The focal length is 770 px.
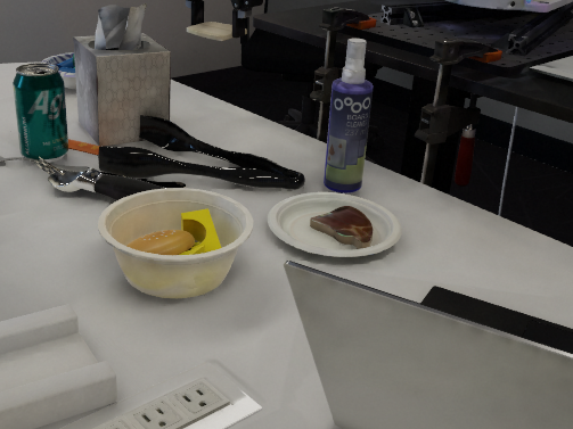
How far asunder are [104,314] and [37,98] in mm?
383

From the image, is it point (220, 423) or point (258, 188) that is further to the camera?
point (258, 188)

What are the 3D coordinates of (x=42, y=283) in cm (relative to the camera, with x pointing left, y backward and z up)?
(24.2, -75.3, -6.9)

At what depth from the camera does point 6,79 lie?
1337 mm

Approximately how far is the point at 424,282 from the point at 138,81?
507 mm

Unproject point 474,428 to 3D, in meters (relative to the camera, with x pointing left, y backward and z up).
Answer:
(-0.113, -0.469, -0.129)

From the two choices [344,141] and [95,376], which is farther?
[344,141]

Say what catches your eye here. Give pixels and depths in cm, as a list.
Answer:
- white plate (292,225): 89.5 cm
- grey tissue box (120,54): 104.3 cm

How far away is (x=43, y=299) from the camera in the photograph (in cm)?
72.8

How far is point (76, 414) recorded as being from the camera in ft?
1.932

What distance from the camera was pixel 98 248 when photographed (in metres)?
0.823

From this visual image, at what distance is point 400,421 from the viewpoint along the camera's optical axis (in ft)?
1.699

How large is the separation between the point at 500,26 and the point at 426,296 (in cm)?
59.5

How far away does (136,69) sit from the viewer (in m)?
1.059

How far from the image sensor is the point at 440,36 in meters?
1.105

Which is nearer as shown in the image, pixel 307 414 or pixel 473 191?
pixel 307 414

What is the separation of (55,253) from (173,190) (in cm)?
14.2

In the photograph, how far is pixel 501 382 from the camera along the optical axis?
40.6 cm
